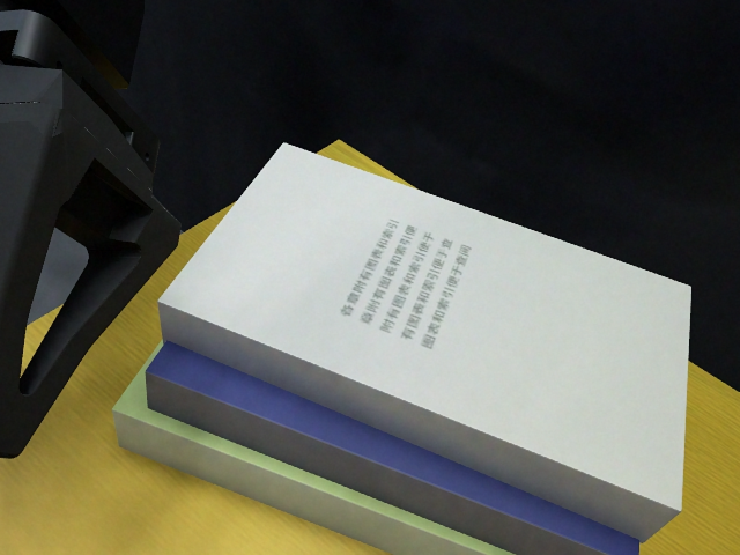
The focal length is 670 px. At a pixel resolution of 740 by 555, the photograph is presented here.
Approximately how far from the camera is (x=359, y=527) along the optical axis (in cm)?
35.6

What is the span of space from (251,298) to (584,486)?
7.11 inches

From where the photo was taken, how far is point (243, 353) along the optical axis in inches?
12.98

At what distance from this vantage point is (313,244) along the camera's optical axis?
36.6 cm

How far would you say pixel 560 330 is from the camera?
0.349 m

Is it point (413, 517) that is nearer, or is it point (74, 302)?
point (74, 302)

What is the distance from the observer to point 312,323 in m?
0.330

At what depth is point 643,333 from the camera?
356mm

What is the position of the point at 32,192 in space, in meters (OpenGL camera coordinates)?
(-0.074, 0.019, -0.147)

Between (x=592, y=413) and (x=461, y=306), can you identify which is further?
(x=461, y=306)

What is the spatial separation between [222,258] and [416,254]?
0.346ft

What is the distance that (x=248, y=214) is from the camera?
37.5 cm

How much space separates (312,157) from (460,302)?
0.137m

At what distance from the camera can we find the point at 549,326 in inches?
13.78

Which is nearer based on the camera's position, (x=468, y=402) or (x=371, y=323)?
(x=468, y=402)

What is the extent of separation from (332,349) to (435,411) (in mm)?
57

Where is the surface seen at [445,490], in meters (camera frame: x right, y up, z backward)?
(0.036, -0.101, -0.316)
